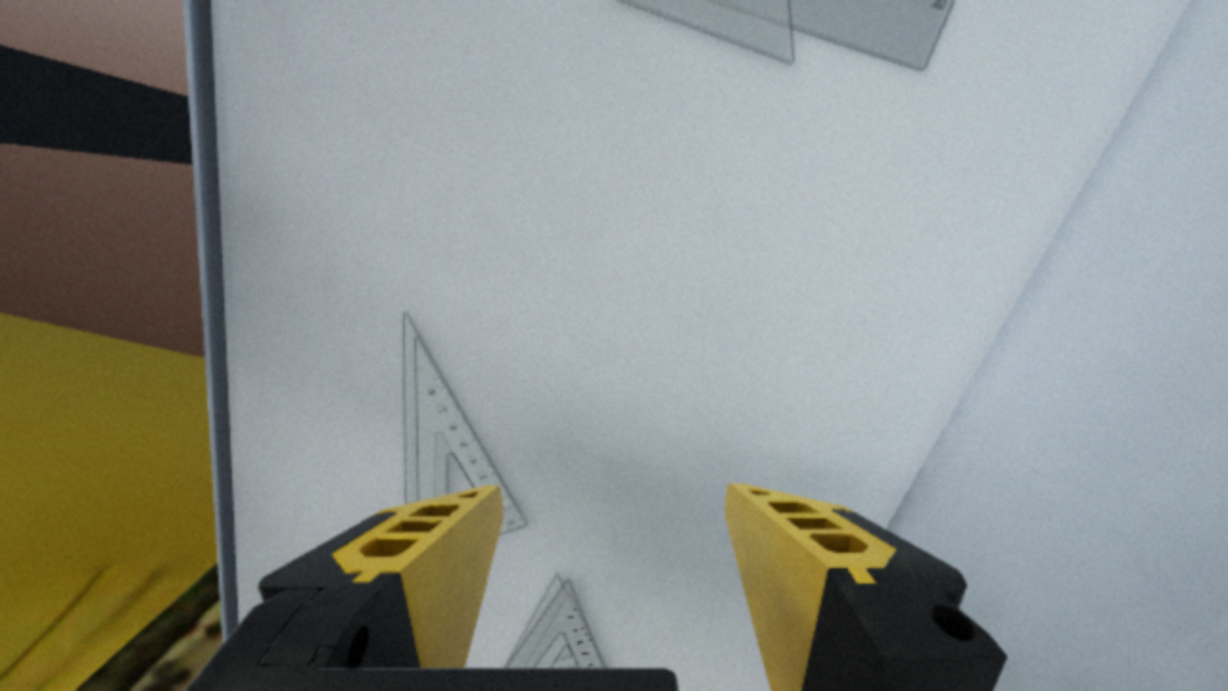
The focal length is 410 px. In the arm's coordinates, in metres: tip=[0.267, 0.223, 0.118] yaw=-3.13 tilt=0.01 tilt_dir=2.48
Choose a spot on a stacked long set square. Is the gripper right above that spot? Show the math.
Stacked long set square: pixel (432, 473)
Spot straight below the gripper: (614, 421)
Gap right in the picture ≈ -0.089 m
Gap up in the picture ≈ -0.026 m
Picture right, in the arm's axes = (cos(yaw), sin(yaw)) = (cos(-3.13), sin(-3.13)) = (-1.000, -0.012)
Picture up, in the arm's axes = (-sin(yaw), cos(yaw)) = (0.012, -1.000)
Move = gap right × picture right + gap up × picture up = -0.089 × (-1.000, -0.012) + (-0.026) × (0.012, -1.000) = (0.089, 0.027) m
New position = tip + move = (0.267, 0.223) + (0.089, 0.027) = (0.356, 0.250) m
Distance to move = √(0.089² + 0.027²) = 0.093 m
Lined up (within 0.02 m)? 0.093 ≥ 0.02, so no
